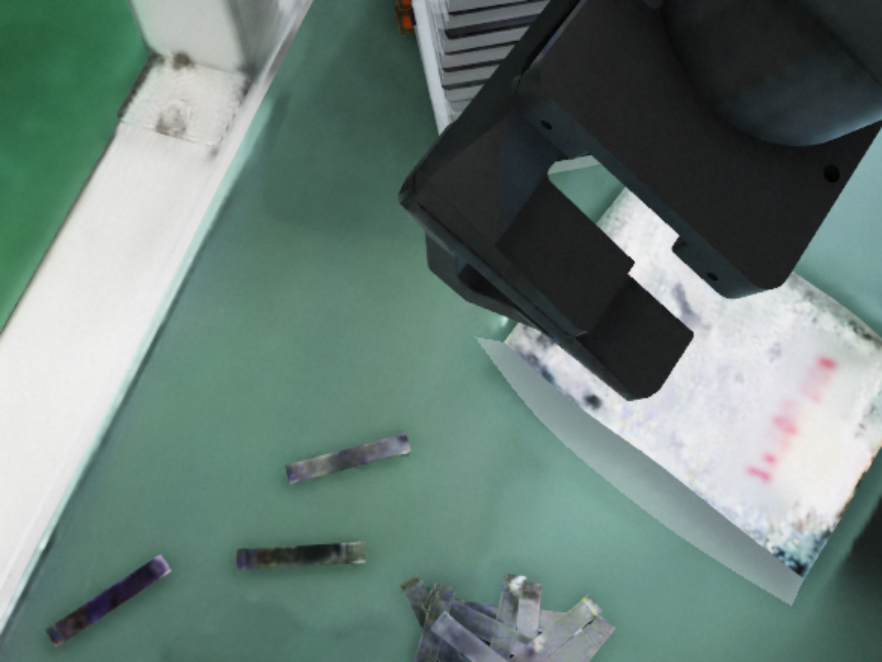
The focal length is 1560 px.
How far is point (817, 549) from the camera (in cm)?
53.1
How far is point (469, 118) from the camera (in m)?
0.307
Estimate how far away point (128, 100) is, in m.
0.621
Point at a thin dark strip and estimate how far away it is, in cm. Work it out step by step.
Location: (245, 563)
Edge pixels: (236, 559), (364, 552)
Apparent size = √((364 - 236)² + (559 - 552)²) = 128 px
Actual size ≈ 4.3 cm
Distance from the camera = focal length · actual size / apparent size = 1560 · 4.3 / 128 = 52.4 cm
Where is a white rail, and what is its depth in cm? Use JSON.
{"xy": [83, 365], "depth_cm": 56.7}
